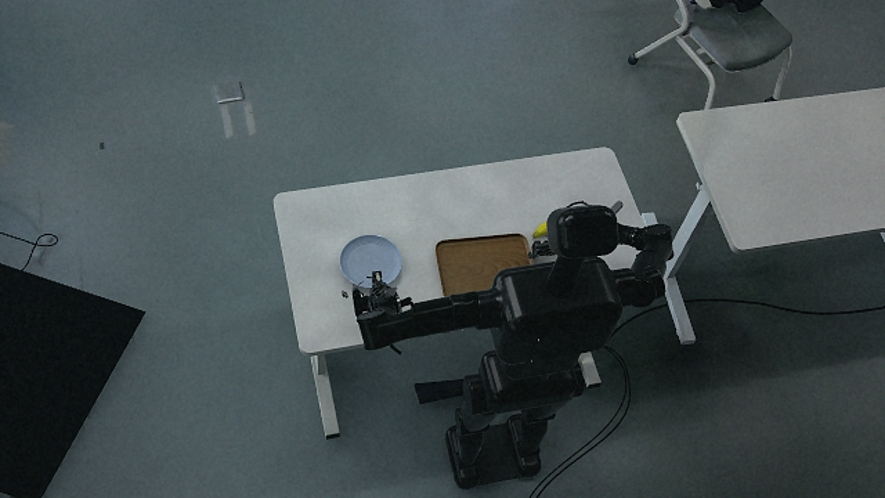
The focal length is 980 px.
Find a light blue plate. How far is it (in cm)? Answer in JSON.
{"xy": [362, 256], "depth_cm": 312.2}
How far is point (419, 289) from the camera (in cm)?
308.3
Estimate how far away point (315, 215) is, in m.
3.20
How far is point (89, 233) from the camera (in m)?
3.95
